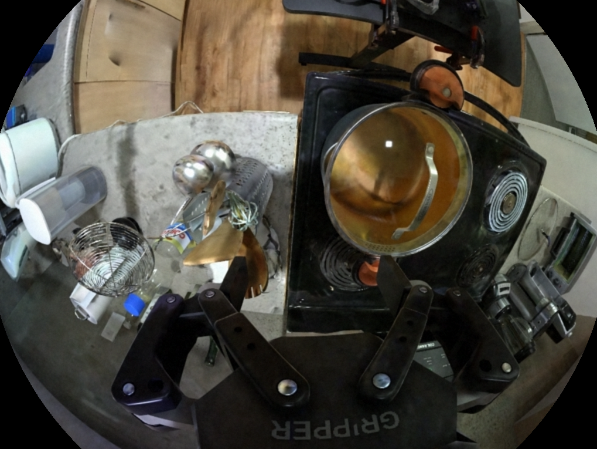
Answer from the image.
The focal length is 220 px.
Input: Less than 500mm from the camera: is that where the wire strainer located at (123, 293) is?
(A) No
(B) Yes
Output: B
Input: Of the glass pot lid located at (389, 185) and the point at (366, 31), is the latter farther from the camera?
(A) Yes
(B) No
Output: A
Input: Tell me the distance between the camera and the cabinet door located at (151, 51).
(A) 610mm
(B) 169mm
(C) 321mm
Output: A
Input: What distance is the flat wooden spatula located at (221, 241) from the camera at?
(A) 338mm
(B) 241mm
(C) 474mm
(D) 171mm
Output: B
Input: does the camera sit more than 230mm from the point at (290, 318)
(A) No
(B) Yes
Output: B
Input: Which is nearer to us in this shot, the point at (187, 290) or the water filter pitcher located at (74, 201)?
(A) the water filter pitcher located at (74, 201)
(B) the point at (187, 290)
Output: A
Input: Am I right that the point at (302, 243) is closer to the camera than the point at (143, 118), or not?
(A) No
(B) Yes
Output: B
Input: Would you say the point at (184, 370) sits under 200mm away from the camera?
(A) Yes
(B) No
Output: B
